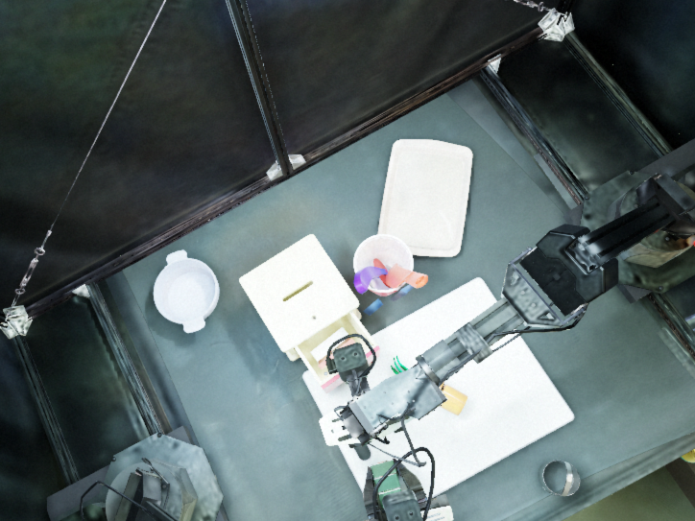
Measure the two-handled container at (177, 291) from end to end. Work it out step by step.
Physical span: about 11.9 cm
Opposite edges: (168, 319), (203, 263)
Apparent span = sqrt((203 - 168)^2 + (319 - 263)^2) = 66 px
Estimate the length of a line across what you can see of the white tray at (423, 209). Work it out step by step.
Physical span: about 15.2 cm
Opposite edges: (384, 191), (467, 203)
Apparent span = sqrt((467 - 384)^2 + (203 - 191)^2) = 84 px
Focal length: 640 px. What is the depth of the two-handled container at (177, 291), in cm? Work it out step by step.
Distance from the camera = focal length * physical span / apparent span = 640 * 11.9 / 66 = 115.4 cm
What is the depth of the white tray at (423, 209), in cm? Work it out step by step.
Distance from the camera = focal length * physical span / apparent span = 640 * 15.2 / 84 = 115.8 cm
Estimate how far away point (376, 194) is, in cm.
121.5
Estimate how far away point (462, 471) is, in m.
1.047
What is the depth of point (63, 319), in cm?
123.2
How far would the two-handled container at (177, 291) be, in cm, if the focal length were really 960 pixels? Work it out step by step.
Distance from the camera = focal length * physical span / apparent span = 960 * 11.9 / 66 = 173.1 cm
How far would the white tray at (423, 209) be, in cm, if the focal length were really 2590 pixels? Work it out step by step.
Distance from the camera = focal length * physical span / apparent span = 2590 * 15.2 / 84 = 468.7 cm
